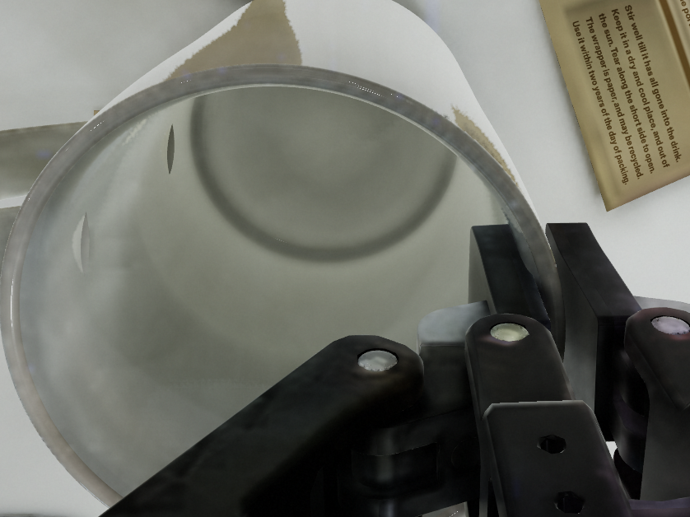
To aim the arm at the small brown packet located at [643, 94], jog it 2.2 inches to the right and 0.2 inches up.
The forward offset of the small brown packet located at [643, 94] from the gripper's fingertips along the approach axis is 4.2 inches.
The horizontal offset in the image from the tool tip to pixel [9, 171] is 4.2 inches to the left.
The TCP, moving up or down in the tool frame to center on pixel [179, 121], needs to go 0.3 inches up.
